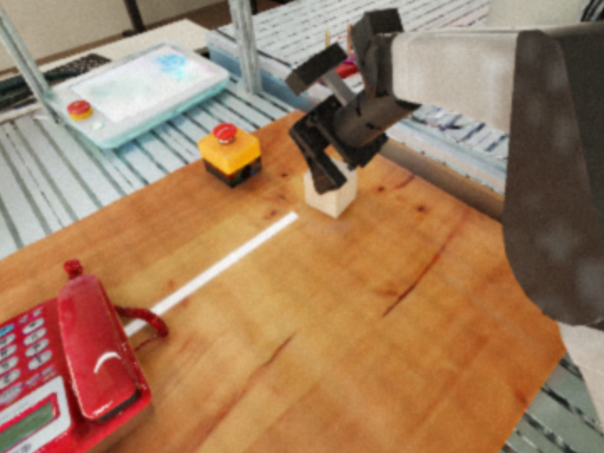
<question>Edge to edge, how wide is the emergency stop button box seen at (234,148)?
A: 14.2 cm
B: 9.9 cm
C: 6.9 cm</question>
<answer>B</answer>
<question>Which one's nearer, the emergency stop button box seen at (234,148) or the robot teach pendant seen at (131,104)?
A: the emergency stop button box
B: the robot teach pendant</question>
<answer>A</answer>
<question>What is the distance between the camera and the black keyboard seen at (5,101)?
A: 87.5 cm
B: 160.6 cm</question>
<answer>A</answer>
